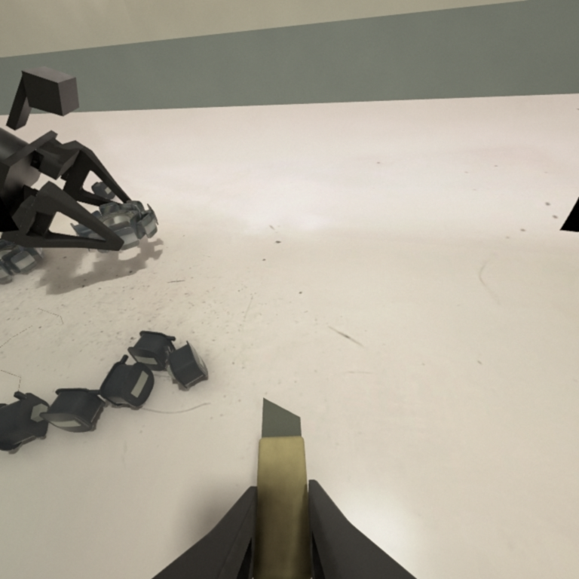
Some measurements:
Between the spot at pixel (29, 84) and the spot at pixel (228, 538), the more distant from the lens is the spot at pixel (29, 84).
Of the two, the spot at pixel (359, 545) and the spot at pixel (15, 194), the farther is the spot at pixel (15, 194).
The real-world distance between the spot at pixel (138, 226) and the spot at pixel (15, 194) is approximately 10.8 centimetres.
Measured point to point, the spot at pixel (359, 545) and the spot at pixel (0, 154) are 36.3 centimetres apart.
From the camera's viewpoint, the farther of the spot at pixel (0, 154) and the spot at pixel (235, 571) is the spot at pixel (0, 154).
